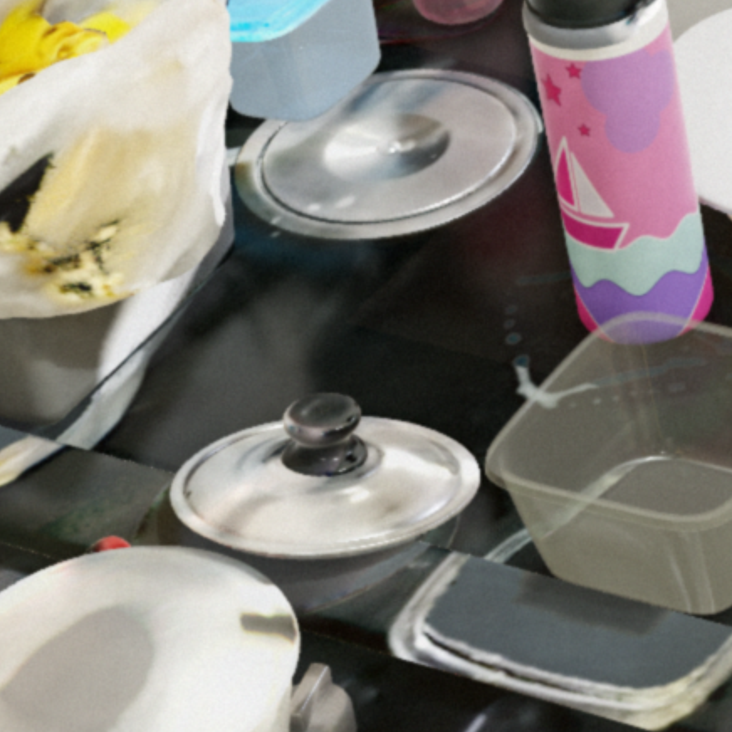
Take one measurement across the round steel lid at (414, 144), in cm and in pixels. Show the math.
True span ≈ 14.3 cm
Edge pixels: (263, 175), (513, 125)
Span in pixels = √((513 - 263)² + (175 - 125)²) = 255 px
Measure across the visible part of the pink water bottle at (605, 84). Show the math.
True span ≈ 7.1 cm
Edge pixels: (539, 94), (677, 74)
Span in pixels = √((677 - 539)² + (94 - 74)²) = 139 px
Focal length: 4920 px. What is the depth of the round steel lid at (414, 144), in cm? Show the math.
Depth = focal length · true span / span in pixels = 4920 · 14.3 / 255 = 275.9 cm
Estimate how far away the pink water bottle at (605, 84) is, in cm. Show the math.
Depth = focal length · true span / span in pixels = 4920 · 7.1 / 139 = 251.3 cm
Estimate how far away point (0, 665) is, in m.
2.05
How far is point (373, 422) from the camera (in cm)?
253.4
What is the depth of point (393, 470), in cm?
245.4
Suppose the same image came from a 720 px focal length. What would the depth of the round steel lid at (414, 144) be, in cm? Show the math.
Depth = focal length · true span / span in pixels = 720 · 14.3 / 255 = 40.4 cm
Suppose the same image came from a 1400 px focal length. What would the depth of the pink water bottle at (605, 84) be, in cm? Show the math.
Depth = focal length · true span / span in pixels = 1400 · 7.1 / 139 = 71.5 cm
